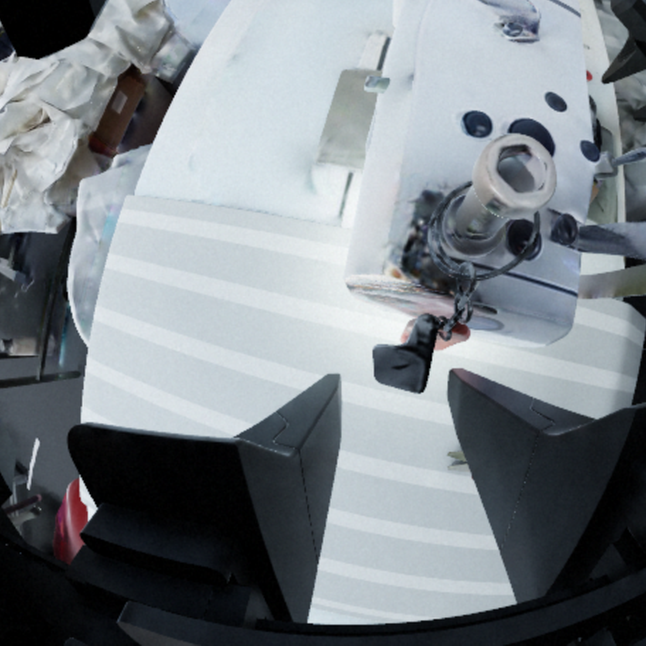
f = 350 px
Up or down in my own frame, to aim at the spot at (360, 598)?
Down.

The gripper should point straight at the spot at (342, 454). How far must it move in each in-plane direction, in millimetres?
Left 23 mm; down 152 mm.

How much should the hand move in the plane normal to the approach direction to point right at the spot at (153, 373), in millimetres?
Left 217 mm; down 96 mm.

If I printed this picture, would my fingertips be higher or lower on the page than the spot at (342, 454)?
Higher.

